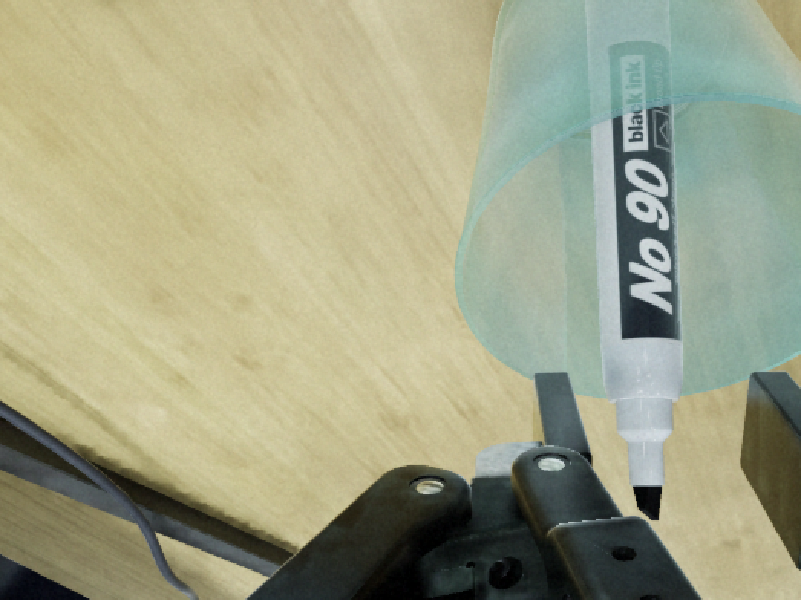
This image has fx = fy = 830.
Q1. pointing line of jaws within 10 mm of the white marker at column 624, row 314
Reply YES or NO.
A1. NO

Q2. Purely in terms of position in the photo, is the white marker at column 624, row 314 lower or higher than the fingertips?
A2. higher

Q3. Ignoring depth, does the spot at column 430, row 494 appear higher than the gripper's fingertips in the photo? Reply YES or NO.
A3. NO

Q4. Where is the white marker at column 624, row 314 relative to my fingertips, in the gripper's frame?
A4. 7 mm to the left; 19 mm up; 6 mm forward

